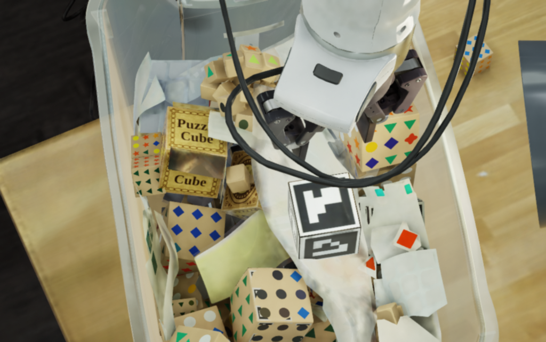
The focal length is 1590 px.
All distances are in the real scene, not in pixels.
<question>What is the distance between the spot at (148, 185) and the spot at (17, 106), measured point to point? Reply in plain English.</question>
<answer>~1.11 m</answer>
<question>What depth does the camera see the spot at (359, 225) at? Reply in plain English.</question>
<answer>I'd say 1.41 m.</answer>
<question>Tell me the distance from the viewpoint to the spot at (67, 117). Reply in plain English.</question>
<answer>The spot at (67, 117) sits about 2.56 m away.</answer>
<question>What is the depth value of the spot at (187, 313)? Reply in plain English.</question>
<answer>Approximately 1.50 m.</answer>
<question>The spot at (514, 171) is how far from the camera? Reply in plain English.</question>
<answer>The depth is 1.69 m.</answer>
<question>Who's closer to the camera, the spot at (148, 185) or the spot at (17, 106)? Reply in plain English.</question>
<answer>It's the spot at (148, 185).</answer>
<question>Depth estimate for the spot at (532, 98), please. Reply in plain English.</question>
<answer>Roughly 1.22 m.</answer>
